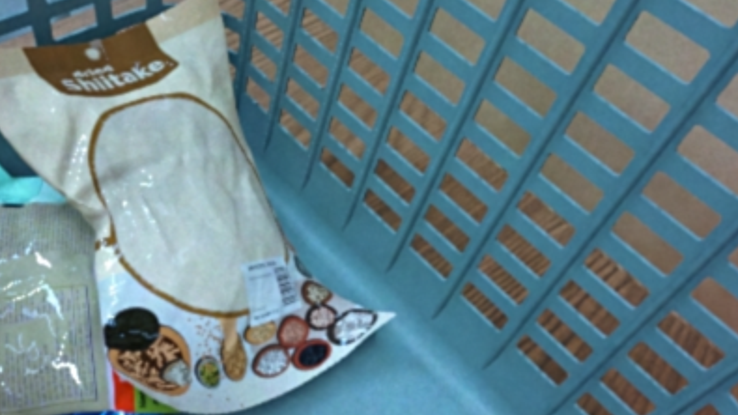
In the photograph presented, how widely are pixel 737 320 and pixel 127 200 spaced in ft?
1.12

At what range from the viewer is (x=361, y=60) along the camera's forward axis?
555mm

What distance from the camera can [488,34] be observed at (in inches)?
11.92

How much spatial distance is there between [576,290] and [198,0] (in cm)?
28.3

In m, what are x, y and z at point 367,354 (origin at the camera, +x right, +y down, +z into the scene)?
(-0.002, 0.079, 0.398)

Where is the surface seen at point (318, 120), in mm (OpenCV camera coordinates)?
(-28, -48, 402)

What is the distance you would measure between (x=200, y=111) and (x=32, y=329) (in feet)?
0.47

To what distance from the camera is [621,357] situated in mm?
325

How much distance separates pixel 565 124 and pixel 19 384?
0.843ft

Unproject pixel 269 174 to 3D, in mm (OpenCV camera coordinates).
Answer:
(-62, -21, 452)

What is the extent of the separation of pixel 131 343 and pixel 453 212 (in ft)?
0.53

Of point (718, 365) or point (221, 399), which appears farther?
point (221, 399)

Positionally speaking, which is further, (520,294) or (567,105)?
(520,294)

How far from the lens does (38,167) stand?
0.33 meters

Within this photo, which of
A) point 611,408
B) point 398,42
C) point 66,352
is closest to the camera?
point 66,352

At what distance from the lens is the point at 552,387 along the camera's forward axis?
1.189ft

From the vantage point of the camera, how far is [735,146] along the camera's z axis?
0.835 feet

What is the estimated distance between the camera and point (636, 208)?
0.951ft

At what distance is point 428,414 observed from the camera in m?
0.39

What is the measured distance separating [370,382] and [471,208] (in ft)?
0.49

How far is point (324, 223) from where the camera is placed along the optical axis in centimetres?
43.5

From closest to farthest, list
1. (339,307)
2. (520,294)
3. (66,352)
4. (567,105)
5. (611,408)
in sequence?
1. (567,105)
2. (66,352)
3. (611,408)
4. (339,307)
5. (520,294)
